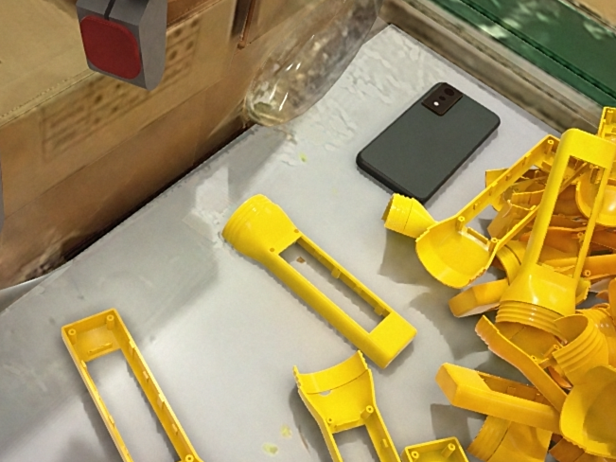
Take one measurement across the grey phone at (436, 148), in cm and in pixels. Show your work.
Physical size ~ 7.7 cm
Opposite edges: (400, 114), (458, 170)
Apparent size = sqrt((458 - 400)**2 + (170 - 114)**2) = 81 px
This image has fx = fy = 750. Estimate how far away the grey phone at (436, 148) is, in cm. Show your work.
Depth = focal length * physical size / apparent size = 750 * 7.7 / 81 = 71.3 cm
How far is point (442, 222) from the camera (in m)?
0.564
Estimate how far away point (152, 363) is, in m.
0.515
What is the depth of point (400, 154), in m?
0.666
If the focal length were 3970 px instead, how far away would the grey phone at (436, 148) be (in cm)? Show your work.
Depth = focal length * physical size / apparent size = 3970 * 7.7 / 81 = 377.4 cm
